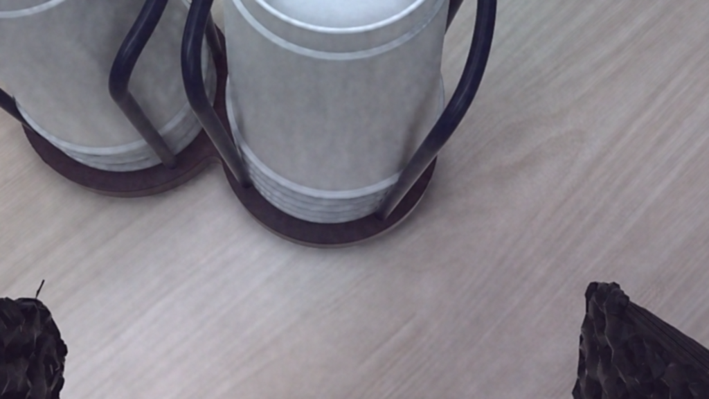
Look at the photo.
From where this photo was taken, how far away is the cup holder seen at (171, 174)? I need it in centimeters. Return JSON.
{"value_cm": 32.9}
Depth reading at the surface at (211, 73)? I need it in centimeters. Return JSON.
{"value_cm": 32.3}
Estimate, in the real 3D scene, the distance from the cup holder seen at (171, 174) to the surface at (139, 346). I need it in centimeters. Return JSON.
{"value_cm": 8.2}
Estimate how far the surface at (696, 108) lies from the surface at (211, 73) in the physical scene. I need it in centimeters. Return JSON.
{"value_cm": 25.0}
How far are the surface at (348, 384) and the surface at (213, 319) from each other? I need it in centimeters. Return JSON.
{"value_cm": 7.1}
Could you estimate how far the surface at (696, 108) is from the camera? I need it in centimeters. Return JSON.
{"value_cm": 36.2}
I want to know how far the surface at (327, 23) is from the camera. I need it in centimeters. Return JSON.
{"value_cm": 17.8}
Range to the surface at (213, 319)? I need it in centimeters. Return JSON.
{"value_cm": 32.7}
